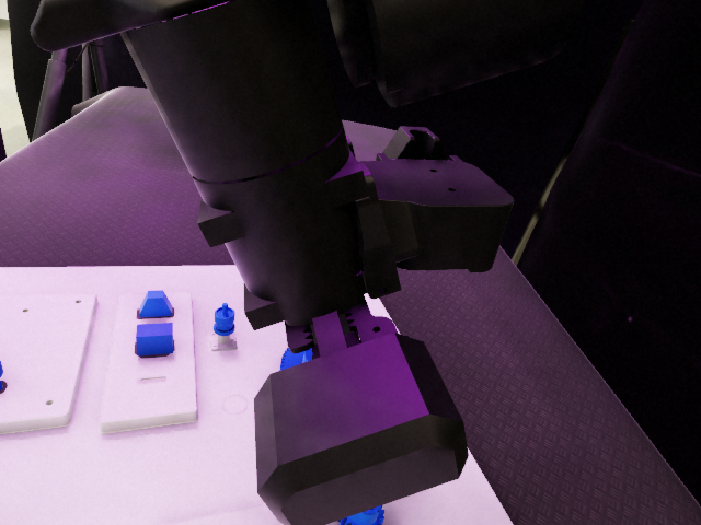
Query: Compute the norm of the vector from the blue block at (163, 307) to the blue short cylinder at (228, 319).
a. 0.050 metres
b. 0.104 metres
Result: a
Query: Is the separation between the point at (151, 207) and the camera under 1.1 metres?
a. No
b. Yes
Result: b
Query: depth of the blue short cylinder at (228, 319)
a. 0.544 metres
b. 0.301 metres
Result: b
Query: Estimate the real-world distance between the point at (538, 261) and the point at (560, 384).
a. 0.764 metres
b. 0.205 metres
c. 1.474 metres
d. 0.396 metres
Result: a
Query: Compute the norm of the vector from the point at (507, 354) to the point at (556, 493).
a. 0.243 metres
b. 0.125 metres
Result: b
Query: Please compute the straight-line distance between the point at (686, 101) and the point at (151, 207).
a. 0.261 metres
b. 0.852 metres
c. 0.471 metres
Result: b
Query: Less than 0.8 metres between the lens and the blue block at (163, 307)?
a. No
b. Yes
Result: b
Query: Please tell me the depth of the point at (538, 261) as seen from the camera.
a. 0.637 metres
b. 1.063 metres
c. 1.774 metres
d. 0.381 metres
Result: b
